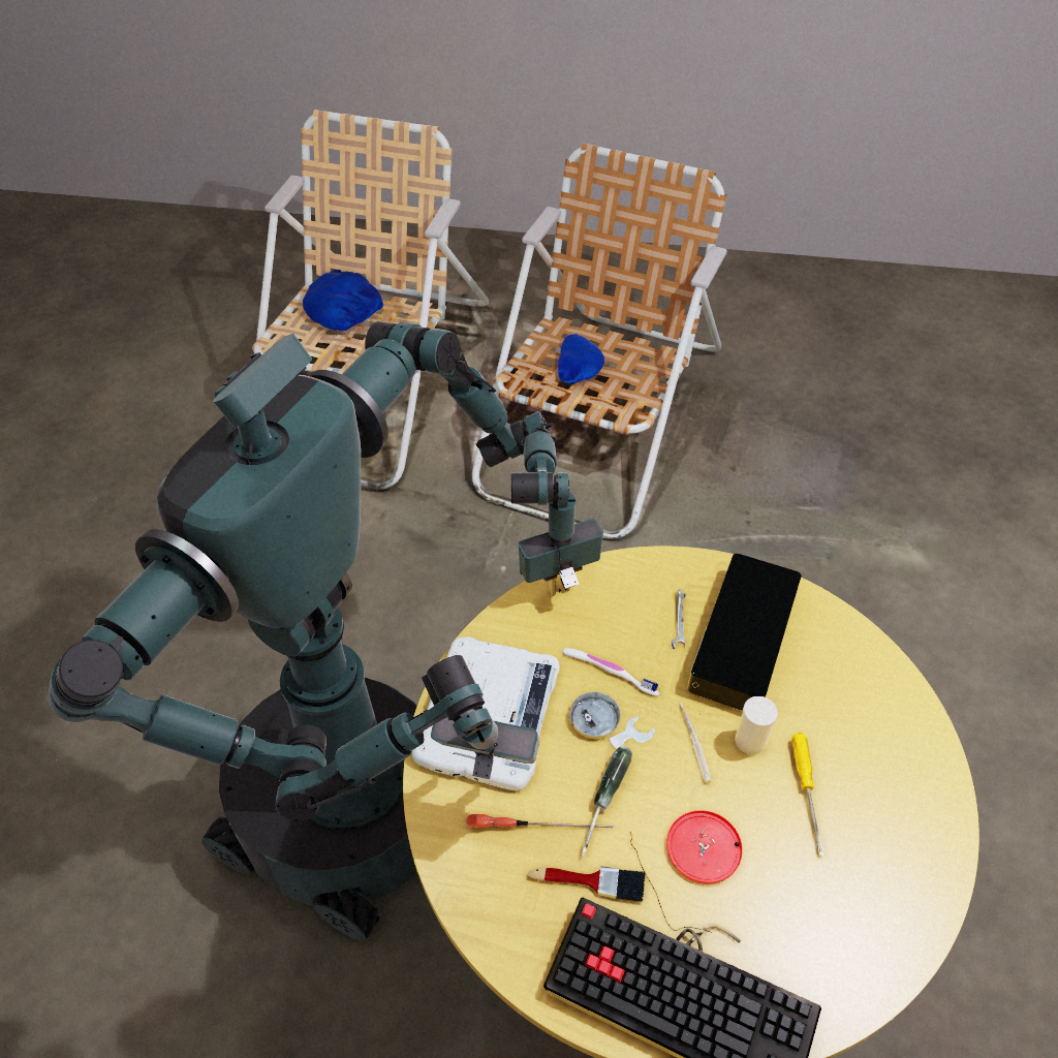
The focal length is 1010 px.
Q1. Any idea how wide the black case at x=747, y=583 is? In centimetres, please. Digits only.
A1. 13

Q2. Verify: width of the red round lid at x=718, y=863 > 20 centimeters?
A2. No.

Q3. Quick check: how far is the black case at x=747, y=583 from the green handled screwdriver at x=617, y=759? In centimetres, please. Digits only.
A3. 44

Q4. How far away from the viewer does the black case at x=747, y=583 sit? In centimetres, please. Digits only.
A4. 190

